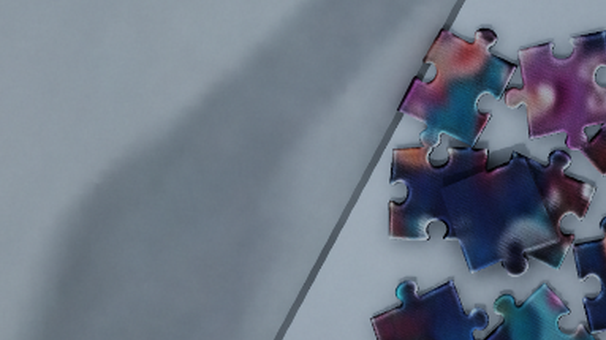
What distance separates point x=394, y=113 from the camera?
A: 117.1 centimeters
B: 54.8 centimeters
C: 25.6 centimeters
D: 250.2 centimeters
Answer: A
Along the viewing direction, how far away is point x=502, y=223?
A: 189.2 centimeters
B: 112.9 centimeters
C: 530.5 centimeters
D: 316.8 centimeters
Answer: B
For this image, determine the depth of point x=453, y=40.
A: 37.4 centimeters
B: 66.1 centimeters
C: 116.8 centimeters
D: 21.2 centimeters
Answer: C
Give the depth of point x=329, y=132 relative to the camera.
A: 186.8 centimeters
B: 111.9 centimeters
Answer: B
